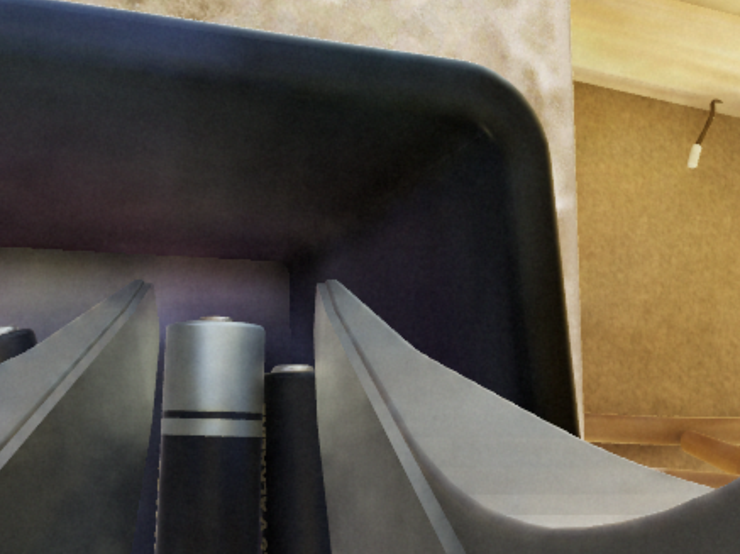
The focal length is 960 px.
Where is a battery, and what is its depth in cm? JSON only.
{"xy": [212, 468], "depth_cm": 12.6}
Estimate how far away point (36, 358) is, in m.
0.084
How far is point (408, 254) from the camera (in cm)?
13.1
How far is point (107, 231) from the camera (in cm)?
13.7
